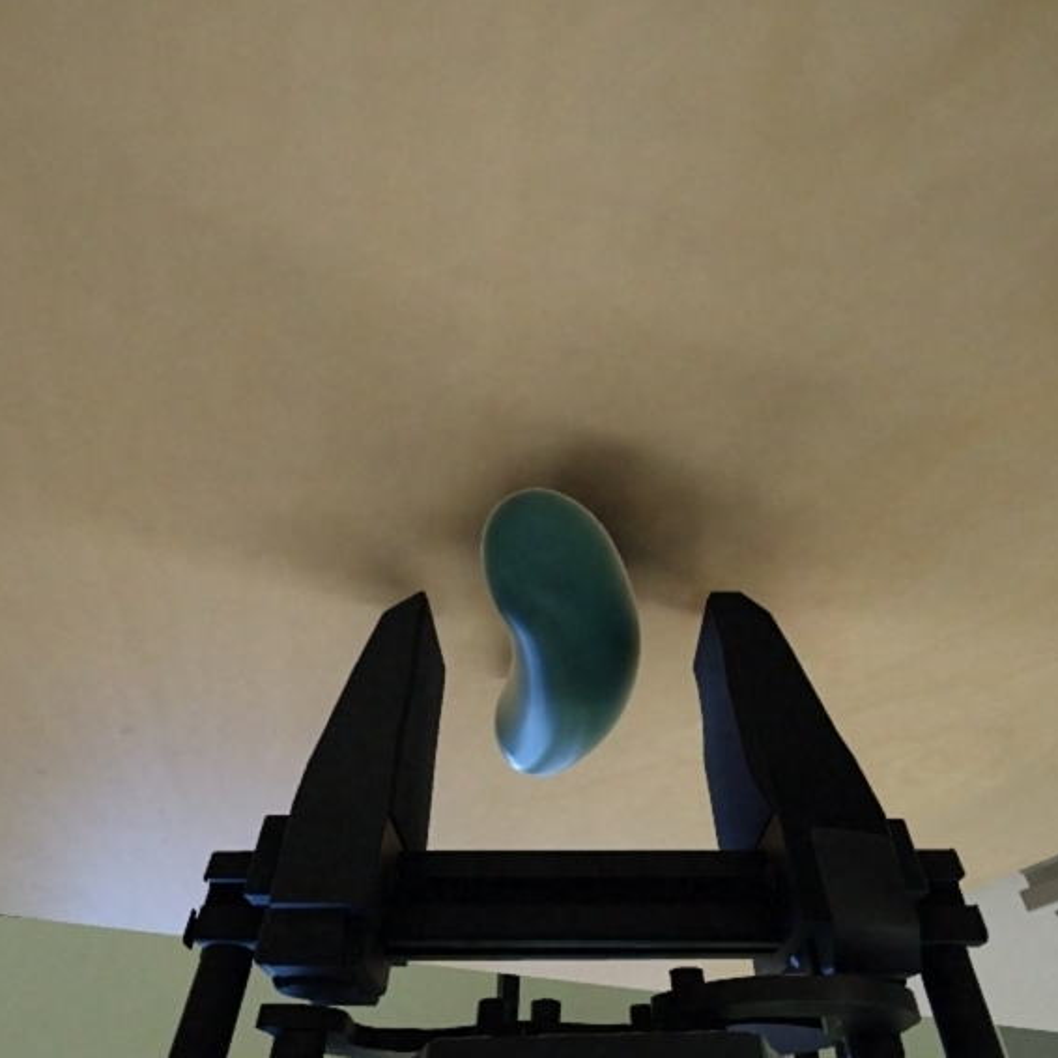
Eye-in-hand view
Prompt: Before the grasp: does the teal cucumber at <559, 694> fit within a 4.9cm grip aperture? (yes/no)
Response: Yes.

